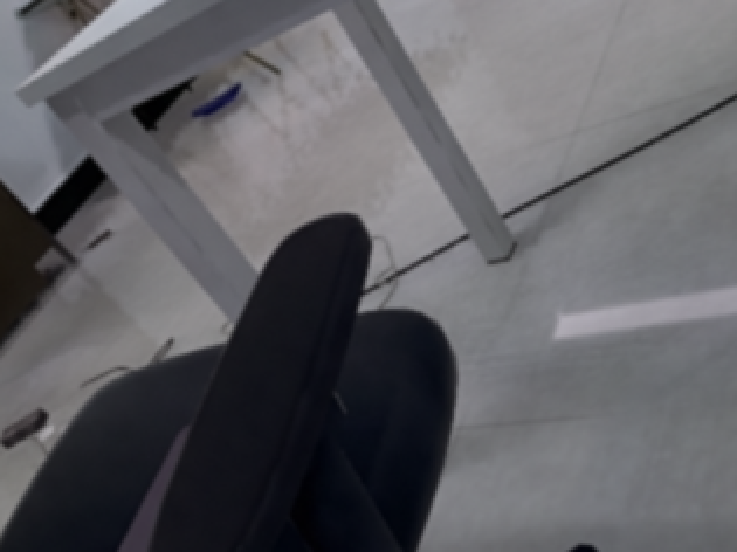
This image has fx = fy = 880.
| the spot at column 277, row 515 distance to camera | 41 centimeters |
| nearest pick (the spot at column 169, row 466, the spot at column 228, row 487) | the spot at column 228, row 487 |
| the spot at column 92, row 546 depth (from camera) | 74 centimeters |
